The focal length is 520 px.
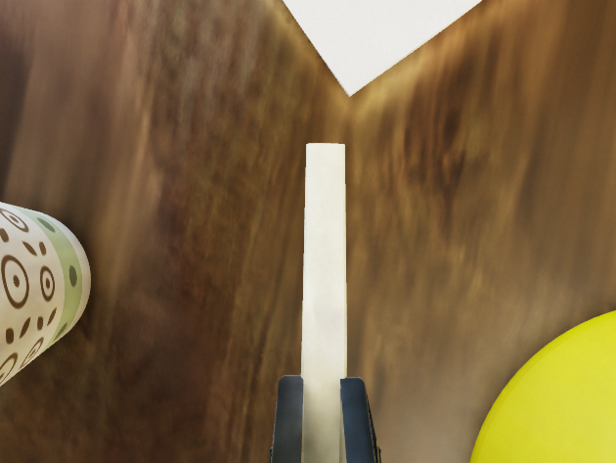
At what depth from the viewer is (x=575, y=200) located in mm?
220

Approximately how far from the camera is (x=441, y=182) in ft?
0.720

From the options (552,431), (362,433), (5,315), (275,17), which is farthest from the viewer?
(275,17)

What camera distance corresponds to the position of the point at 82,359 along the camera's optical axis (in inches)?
8.64

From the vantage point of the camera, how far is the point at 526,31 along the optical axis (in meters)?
0.218

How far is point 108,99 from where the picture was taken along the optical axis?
0.217 metres

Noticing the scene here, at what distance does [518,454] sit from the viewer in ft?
0.664

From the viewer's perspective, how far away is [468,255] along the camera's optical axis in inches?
8.66

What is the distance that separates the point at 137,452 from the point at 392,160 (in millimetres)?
164

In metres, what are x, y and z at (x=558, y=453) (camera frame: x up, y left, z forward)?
(-0.081, -0.091, 0.190)

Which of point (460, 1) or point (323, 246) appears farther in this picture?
point (460, 1)

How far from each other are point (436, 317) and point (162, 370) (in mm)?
118

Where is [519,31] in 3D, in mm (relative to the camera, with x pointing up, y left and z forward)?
(84, -89, 218)

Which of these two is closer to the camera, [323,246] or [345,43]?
[323,246]

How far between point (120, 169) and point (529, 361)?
0.621 ft

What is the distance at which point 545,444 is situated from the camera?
0.195 meters

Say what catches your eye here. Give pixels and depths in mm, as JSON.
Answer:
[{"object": "white spoon", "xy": [318, 450], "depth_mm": 130}]

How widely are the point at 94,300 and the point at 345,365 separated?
0.132 m
